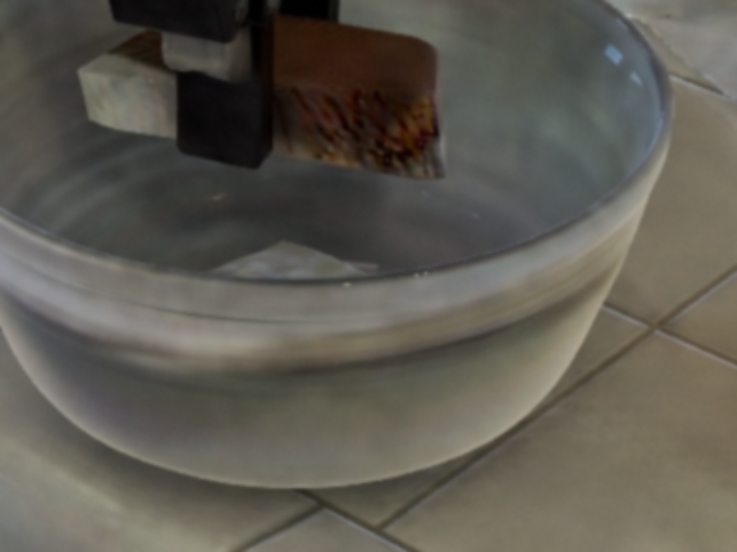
(1) Does the whitish sheet at (717, 15) lie beyond 400 millimeters of the camera? Reply YES or NO.
Solution: YES
(2) Find the distance between point (461, 25) and point (134, 136). Give it in millimetres.
Solution: 88 millimeters
(3) Could you check which is nearer to the camera, point (134, 136) or point (262, 453)?
Solution: Point (262, 453)
(4) What's the depth to point (271, 115) (millimetres)?
Solution: 621 millimeters
(5) depth of point (587, 34)
Give it in millimetres.
Solution: 668 millimeters
